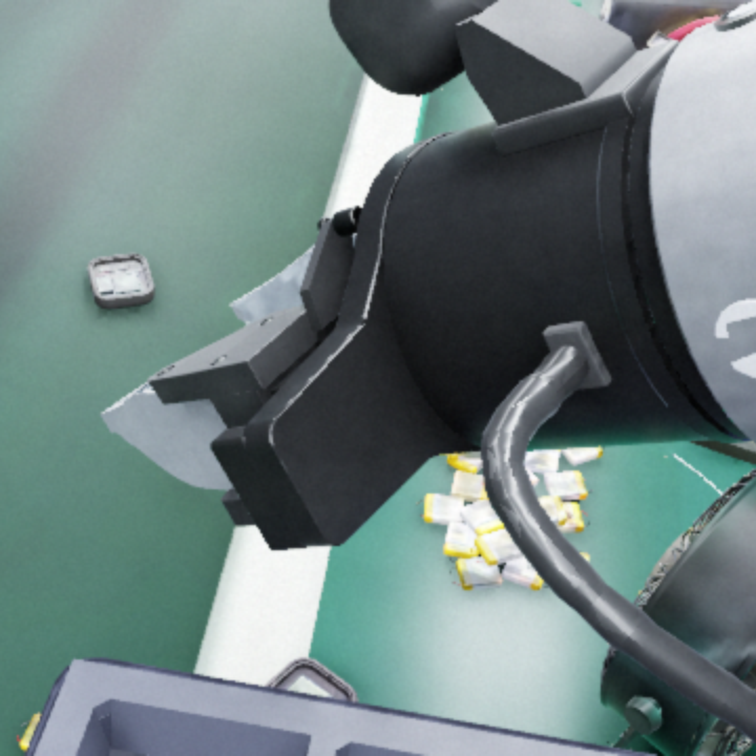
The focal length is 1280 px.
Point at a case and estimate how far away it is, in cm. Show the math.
Pixel: (112, 274)
Endpoints: (90, 285), (152, 277)
Span in pixels = sqrt((152 - 90)^2 + (285 - 277)^2) = 63 px
Physical span: about 3.7 cm
Depth = focal length * physical span / span in pixels = 1280 * 3.7 / 63 = 75.2 cm
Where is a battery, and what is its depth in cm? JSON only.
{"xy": [439, 505], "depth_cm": 61.7}
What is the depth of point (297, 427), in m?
0.219
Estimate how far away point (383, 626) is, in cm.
56.7
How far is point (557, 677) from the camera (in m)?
0.551
